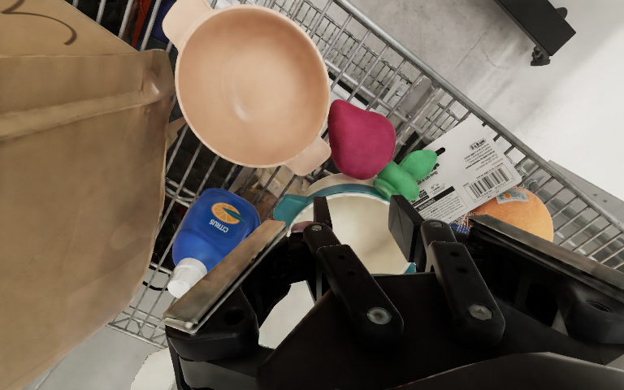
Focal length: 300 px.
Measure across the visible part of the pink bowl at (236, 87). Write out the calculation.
Actual size ≈ 12.1 cm
Edges: (245, 4), (247, 167)
Apparent size = √((247 - 245)² + (167 - 4)²) = 163 px
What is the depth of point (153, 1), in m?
0.564
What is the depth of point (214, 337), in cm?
7.4
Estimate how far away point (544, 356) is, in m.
0.042
